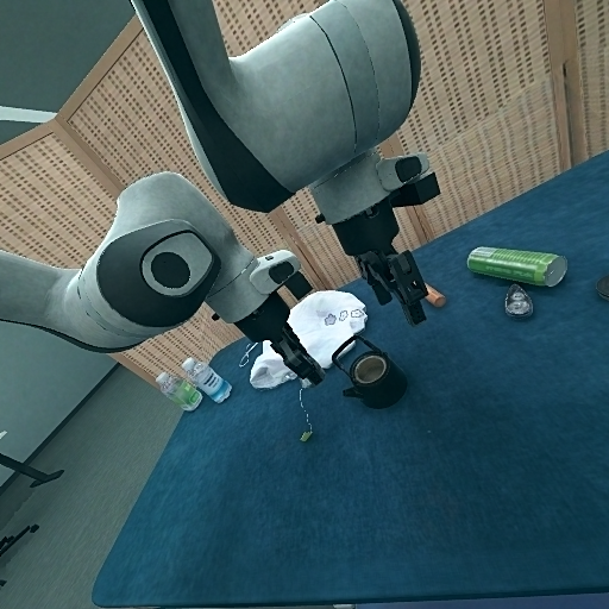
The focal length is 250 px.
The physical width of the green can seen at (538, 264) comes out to 0.054 m.
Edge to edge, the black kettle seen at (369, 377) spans 0.140 m.
